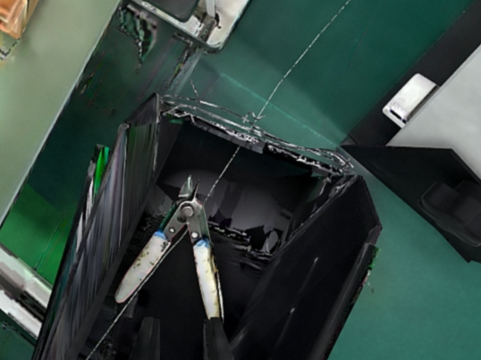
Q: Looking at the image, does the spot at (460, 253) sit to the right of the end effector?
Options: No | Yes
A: Yes
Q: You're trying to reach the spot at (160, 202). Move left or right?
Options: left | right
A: left
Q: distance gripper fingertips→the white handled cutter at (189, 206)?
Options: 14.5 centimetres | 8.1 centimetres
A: 8.1 centimetres
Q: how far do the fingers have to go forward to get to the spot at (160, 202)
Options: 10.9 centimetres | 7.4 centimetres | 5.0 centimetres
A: 10.9 centimetres
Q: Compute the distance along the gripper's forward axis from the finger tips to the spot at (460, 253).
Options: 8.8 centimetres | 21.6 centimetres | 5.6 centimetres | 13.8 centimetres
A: 8.8 centimetres
